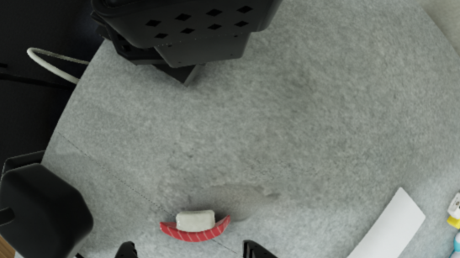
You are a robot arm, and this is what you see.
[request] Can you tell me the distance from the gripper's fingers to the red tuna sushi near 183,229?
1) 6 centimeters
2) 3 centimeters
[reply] 2) 3 centimeters
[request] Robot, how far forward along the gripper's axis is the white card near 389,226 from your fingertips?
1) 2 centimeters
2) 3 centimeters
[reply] 2) 3 centimeters
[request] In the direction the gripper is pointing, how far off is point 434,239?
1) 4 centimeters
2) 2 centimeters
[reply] 1) 4 centimeters
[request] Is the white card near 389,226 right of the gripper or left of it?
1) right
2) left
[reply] 1) right
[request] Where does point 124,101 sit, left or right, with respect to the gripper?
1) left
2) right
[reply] 1) left
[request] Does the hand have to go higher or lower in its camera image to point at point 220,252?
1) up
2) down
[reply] 2) down
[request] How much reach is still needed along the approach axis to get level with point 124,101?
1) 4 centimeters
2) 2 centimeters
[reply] 1) 4 centimeters
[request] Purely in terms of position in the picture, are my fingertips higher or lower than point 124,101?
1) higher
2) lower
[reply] 2) lower
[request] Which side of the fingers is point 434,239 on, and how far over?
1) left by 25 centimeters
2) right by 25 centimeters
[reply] 2) right by 25 centimeters
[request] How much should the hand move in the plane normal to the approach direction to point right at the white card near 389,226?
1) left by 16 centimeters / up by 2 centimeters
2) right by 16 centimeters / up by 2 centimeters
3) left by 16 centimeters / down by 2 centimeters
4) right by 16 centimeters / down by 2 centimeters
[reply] 4) right by 16 centimeters / down by 2 centimeters
